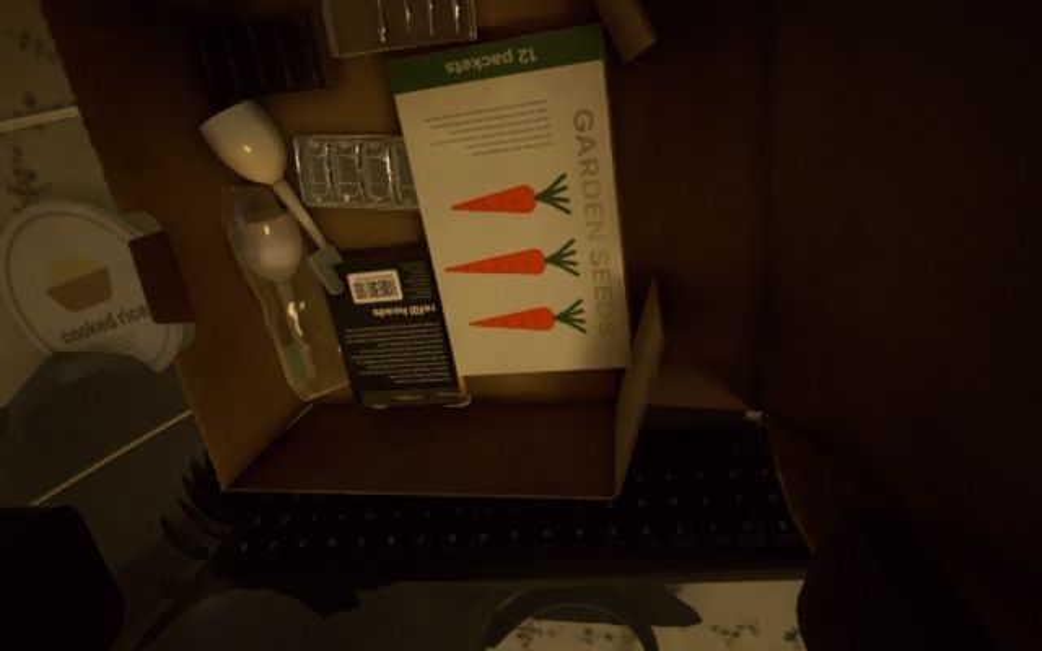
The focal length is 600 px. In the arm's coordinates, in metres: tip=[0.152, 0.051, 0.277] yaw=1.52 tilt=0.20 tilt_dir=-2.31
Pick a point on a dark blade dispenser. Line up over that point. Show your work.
Dark blade dispenser: pixel (232, 69)
Going straight down, the gripper lands at: (579, 178)
Offset right in the picture ≈ -0.206 m
Offset up in the picture ≈ 0.053 m
Picture right, in the arm's axes = (cos(yaw), sin(yaw)) = (cos(1.52), sin(1.52)) = (0.051, 0.999)
Picture up, in the arm's axes = (-sin(yaw), cos(yaw)) = (-0.999, 0.051)
Move = offset right · picture right + offset up · picture up = -0.206 · (0.051, 0.999) + 0.053 · (-0.999, 0.051) = (-0.063, -0.203) m
Goal = tip + move = (0.152, 0.051) + (-0.063, -0.203) = (0.089, -0.152) m
Distance to move = √((-0.063)² + (-0.203)²) = 0.213 m
Lined up before the move (within 0.02 m)? 0.213 ≥ 0.02, so no
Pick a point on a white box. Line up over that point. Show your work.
White box: pixel (520, 298)
Going straight down, the gripper lands at: (579, 178)
Offset right in the picture ≈ -0.032 m
Offset up in the picture ≈ -0.071 m
Picture right, in the arm's axes = (cos(yaw), sin(yaw)) = (cos(1.52), sin(1.52)) = (0.051, 0.999)
Picture up, in the arm's axes = (-sin(yaw), cos(yaw)) = (-0.999, 0.051)
Move = offset right · picture right + offset up · picture up = -0.032 · (0.051, 0.999) + (-0.071) · (-0.999, 0.051) = (0.069, -0.036) m
Goal = tip + move = (0.152, 0.051) + (0.069, -0.036) = (0.221, 0.015) m
Distance to move = √(0.069² + (-0.036)²) = 0.078 m
Lined up before the move (within 0.02 m)? 0.078 ≥ 0.02, so no
